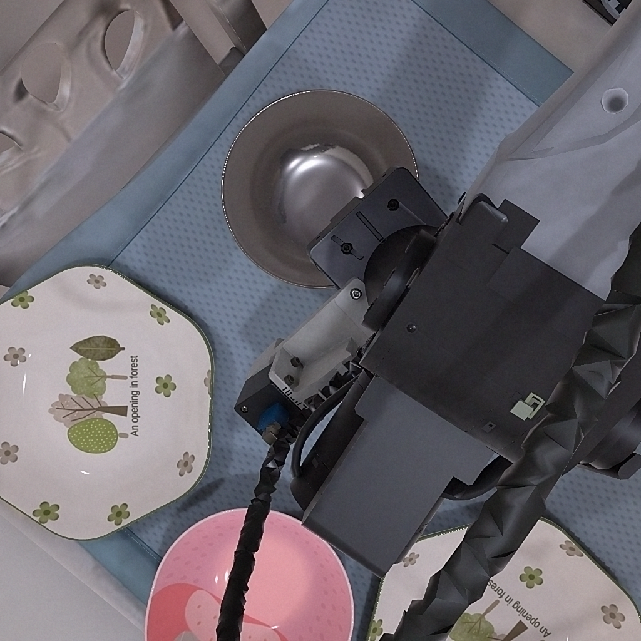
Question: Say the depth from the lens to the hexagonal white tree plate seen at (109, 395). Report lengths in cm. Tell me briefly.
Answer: 57.3 centimeters, roughly.

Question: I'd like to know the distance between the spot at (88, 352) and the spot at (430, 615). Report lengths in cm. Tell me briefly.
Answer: Roughly 46.5 centimeters in a straight line.

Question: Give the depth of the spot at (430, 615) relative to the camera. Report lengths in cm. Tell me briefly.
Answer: 15.3 centimeters.

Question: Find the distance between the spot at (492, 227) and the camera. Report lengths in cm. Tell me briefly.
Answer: Somewhere near 19.4 centimeters.

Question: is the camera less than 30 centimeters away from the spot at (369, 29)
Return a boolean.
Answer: false

